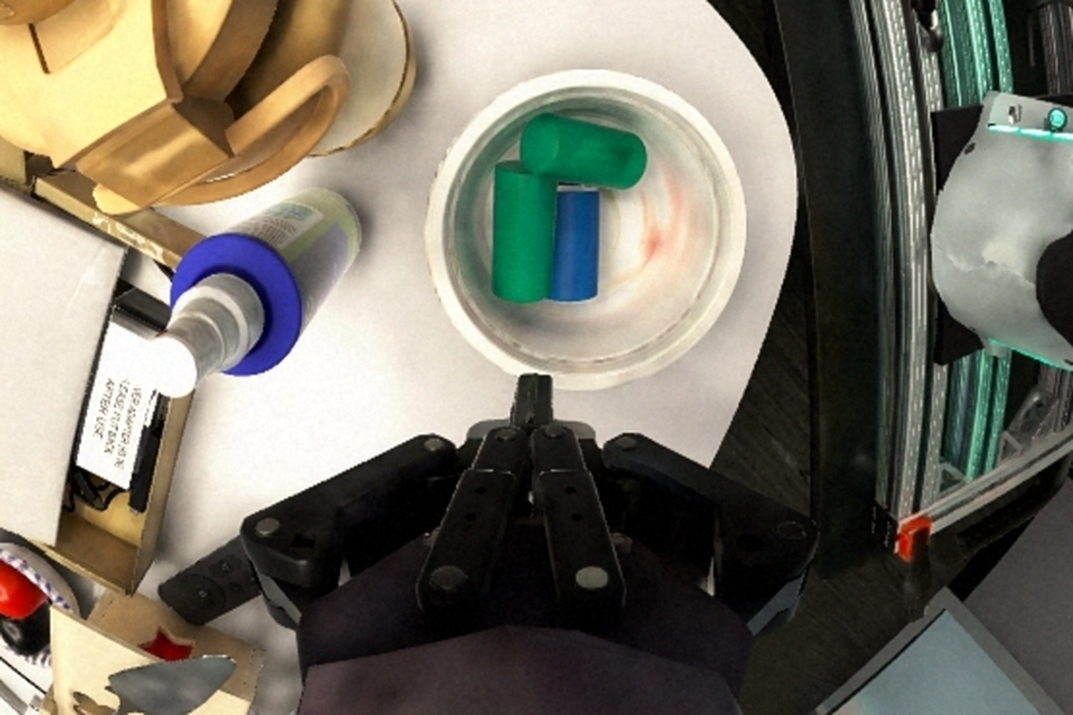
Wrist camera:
The green block at pixel (519, 221) width? A rough figure will do. Spell it out. -> One inch
How big is the green block at pixel (519, 221) along its longest side? A rough figure will do. Spell it out. -> Three inches
